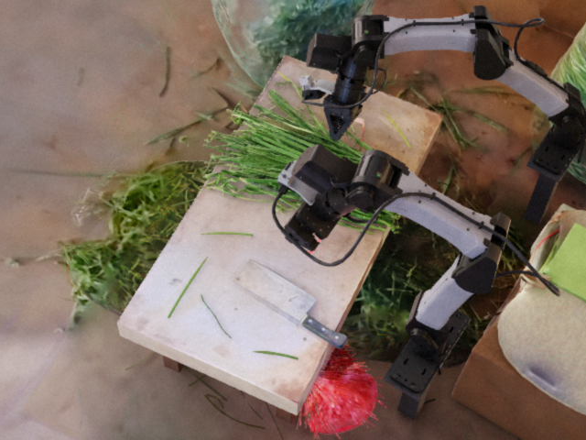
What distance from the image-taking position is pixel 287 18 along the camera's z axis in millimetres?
2636

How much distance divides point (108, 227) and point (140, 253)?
114mm

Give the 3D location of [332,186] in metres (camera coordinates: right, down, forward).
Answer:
(0.065, -0.054, 1.771)

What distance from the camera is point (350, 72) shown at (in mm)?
2217

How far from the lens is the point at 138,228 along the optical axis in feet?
8.66

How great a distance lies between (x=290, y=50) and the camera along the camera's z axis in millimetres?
2746

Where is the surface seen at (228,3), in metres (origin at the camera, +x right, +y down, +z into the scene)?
(-0.162, -0.543, 2.735)

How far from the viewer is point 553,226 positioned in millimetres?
2354

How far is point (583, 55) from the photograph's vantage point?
2.53m

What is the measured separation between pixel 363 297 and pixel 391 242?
17.8 centimetres

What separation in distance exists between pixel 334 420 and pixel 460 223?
2.025 feet

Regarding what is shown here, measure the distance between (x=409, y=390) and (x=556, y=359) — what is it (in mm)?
307

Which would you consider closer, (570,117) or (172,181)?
(570,117)

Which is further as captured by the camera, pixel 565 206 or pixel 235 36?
pixel 235 36

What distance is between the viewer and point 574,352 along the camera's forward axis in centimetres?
217.0

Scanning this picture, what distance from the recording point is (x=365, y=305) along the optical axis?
99.67 inches
